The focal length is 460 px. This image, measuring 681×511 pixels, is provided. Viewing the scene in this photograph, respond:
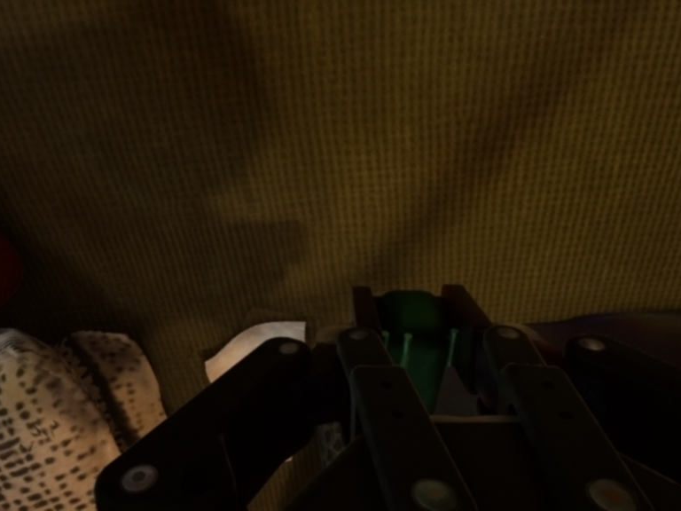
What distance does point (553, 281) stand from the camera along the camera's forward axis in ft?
1.285

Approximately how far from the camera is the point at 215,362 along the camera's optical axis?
1.280ft

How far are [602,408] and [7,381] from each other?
0.304 meters

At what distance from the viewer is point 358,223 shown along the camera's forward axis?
1.148 ft

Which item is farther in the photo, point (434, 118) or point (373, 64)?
point (434, 118)

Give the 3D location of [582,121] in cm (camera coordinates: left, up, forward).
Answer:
(-16.3, 9.1, 31.9)

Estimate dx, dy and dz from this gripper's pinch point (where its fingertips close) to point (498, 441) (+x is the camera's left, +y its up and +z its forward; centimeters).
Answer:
(-0.6, -1.6, -8.1)

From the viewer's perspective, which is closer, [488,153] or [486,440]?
[486,440]

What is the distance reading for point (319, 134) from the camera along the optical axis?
310 millimetres

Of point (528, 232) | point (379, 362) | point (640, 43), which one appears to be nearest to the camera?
point (379, 362)

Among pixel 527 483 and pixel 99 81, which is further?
pixel 99 81

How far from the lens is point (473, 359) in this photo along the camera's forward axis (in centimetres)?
13.6

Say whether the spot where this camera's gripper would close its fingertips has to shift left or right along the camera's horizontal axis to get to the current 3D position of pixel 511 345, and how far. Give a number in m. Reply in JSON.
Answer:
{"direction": "right", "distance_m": 0.019}

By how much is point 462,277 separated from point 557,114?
0.140m

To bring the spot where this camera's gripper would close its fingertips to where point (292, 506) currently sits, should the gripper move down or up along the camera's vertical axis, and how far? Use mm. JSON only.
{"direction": "down", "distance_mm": 21}

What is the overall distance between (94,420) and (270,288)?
0.155 metres

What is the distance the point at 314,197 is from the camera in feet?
1.101

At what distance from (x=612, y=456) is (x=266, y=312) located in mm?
331

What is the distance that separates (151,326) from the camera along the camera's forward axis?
383mm

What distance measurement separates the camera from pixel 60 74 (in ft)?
0.924

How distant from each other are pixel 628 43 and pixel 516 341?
274 mm

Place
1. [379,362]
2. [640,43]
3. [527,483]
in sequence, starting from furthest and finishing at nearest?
[640,43]
[379,362]
[527,483]

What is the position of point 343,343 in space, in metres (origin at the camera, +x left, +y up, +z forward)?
(-0.001, -0.022, 0.117)

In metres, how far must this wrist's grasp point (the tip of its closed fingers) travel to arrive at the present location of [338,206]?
0.182

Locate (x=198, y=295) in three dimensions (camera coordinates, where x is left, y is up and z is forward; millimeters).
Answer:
(116, -33, 371)

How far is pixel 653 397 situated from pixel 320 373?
7.4cm

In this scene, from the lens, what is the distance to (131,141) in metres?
0.304
